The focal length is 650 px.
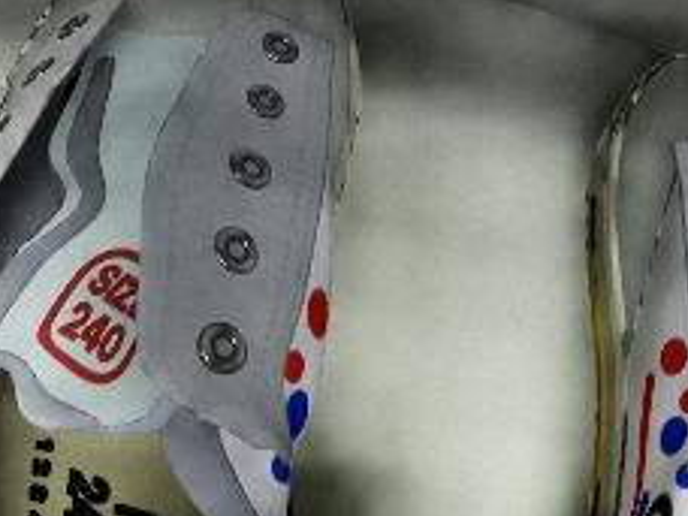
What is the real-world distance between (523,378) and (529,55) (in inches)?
4.38

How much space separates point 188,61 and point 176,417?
72 millimetres

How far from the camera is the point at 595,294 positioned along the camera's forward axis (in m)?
0.18

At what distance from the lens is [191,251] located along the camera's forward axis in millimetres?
101

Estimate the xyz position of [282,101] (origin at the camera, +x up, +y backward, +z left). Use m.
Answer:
(0.031, -0.126, 0.012)

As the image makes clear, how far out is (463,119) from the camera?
0.661 ft

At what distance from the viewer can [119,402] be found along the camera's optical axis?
0.303ft

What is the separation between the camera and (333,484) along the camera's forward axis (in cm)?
16.0

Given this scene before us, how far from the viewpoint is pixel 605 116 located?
212 millimetres

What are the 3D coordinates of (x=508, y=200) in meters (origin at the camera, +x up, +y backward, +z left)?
(0.018, -0.194, -0.050)

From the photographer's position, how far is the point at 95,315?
95 millimetres

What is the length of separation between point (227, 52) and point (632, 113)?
0.12 m

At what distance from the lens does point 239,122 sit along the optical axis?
4.69 inches

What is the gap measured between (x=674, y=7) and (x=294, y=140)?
0.17m

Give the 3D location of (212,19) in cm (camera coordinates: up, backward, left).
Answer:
(5.2, -13.3, 2.7)

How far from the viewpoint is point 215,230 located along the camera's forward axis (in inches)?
4.15
